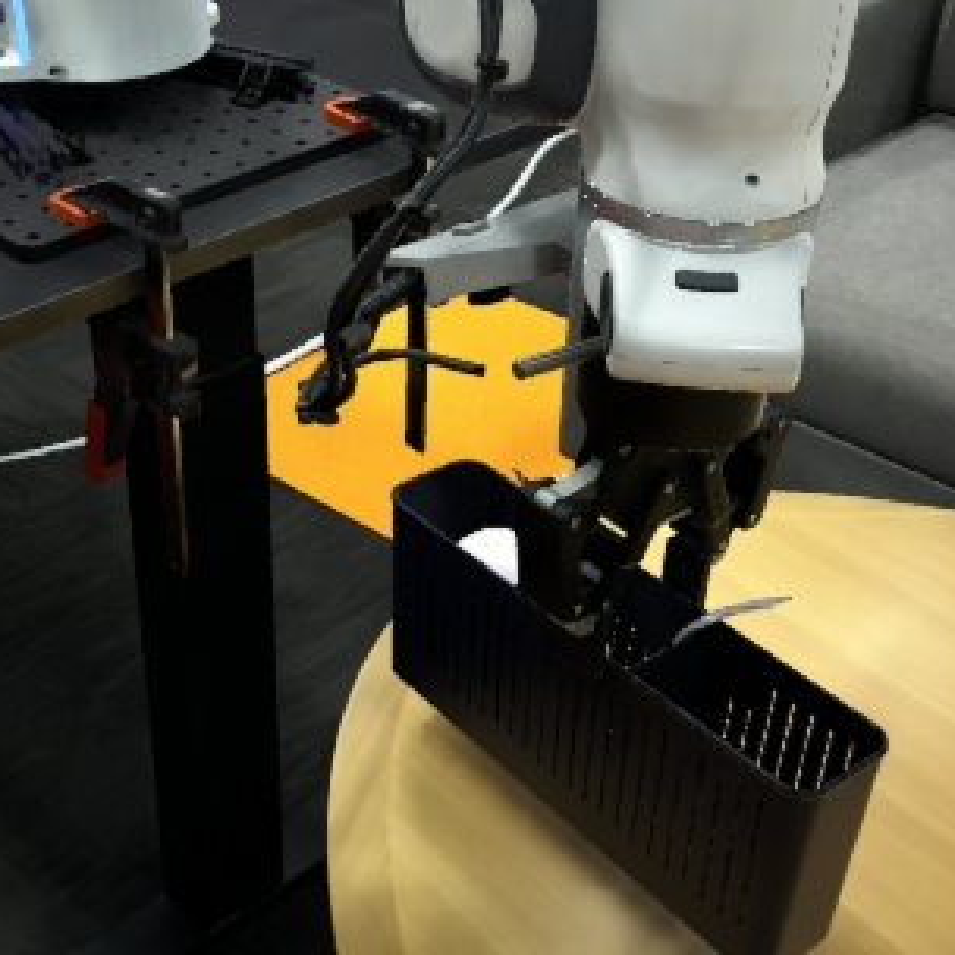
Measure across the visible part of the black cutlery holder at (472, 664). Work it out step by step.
True span ≈ 25.2 cm
Opposite edges: (392, 568), (847, 871)
Apparent span = √((847 − 392)² + (871 − 568)²) = 547 px
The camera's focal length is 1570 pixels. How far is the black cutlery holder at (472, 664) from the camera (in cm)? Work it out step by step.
Distance = focal length × true span / apparent span = 1570 × 25.2 / 547 = 72.3 cm
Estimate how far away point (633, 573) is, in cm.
72.9
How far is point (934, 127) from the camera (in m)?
1.930
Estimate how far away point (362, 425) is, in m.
2.154
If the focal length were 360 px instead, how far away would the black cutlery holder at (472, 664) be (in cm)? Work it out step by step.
Distance = focal length × true span / apparent span = 360 × 25.2 / 547 = 16.6 cm
